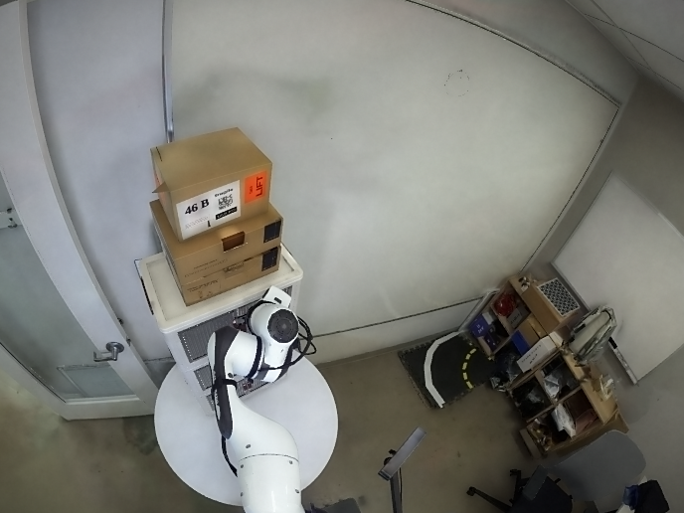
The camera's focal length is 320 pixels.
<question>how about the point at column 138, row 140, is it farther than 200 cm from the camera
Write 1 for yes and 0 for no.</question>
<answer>0</answer>
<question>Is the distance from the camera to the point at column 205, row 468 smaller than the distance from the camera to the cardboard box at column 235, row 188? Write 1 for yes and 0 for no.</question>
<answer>0</answer>
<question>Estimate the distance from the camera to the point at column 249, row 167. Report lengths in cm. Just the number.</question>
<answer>71.9</answer>
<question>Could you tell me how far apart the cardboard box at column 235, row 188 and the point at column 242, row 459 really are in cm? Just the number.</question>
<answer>58.1</answer>
